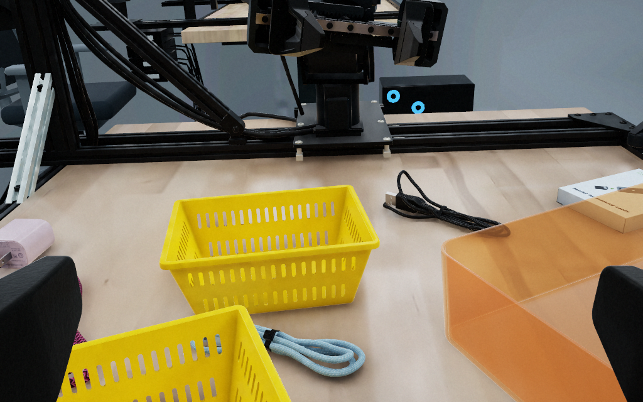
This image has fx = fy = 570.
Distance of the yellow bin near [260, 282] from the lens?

0.404m

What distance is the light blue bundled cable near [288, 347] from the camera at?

0.371m

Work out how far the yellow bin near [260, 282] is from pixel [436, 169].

0.345m

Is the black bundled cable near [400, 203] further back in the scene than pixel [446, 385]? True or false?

true

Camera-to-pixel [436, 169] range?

0.681m

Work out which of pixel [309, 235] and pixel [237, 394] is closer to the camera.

pixel [237, 394]

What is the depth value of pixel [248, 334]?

0.307m

